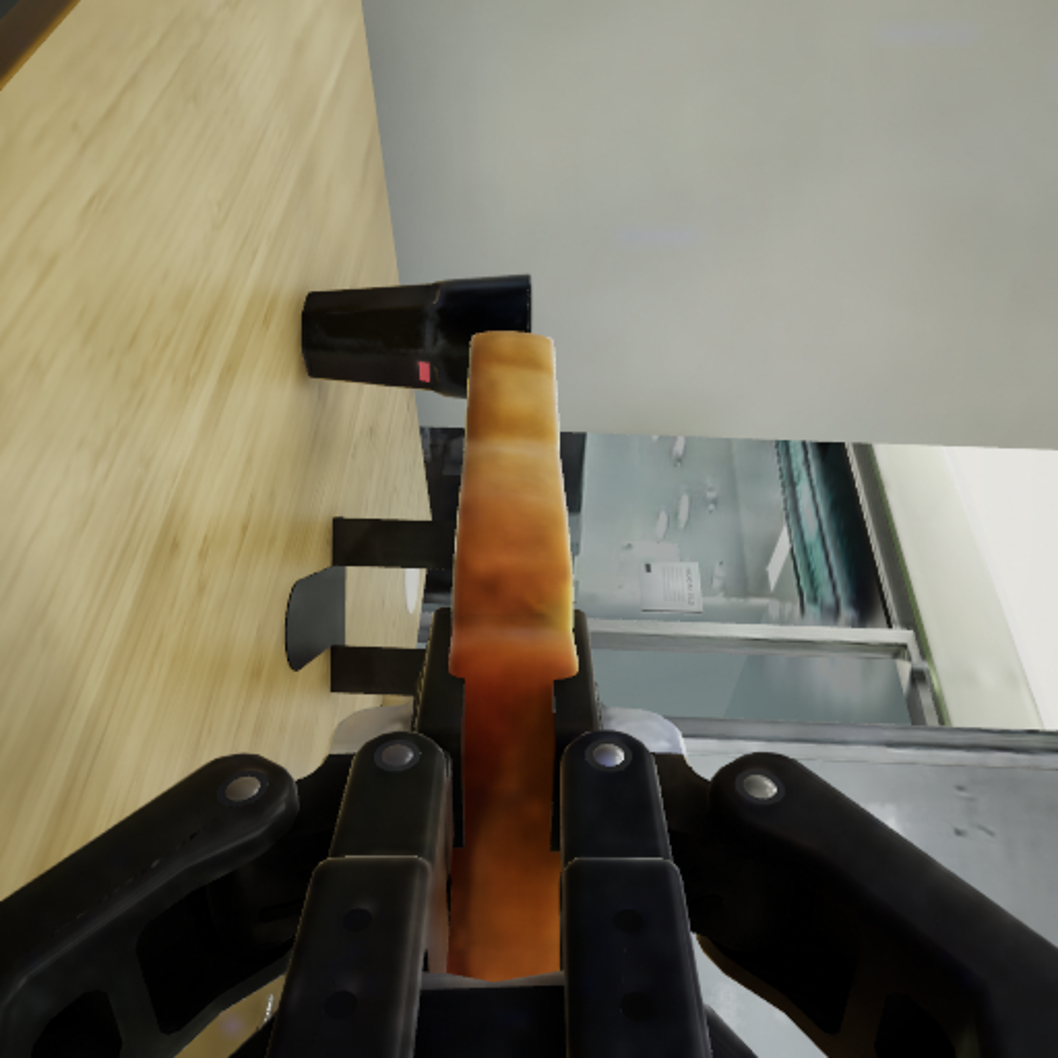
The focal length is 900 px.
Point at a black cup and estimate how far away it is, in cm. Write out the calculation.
Location: (366, 333)
Edge pixels: (414, 285), (422, 390)
Apparent span = sqrt((422 - 414)^2 + (390 - 285)^2) = 105 px
Actual span ≈ 6.0 cm
Distance from the camera = focal length * actual span / apparent span = 900 * 6.0 / 105 = 51.4 cm
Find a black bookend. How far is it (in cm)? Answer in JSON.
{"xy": [426, 544], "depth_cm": 60.0}
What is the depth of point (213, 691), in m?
0.400
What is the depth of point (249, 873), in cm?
10.9
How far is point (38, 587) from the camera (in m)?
0.261
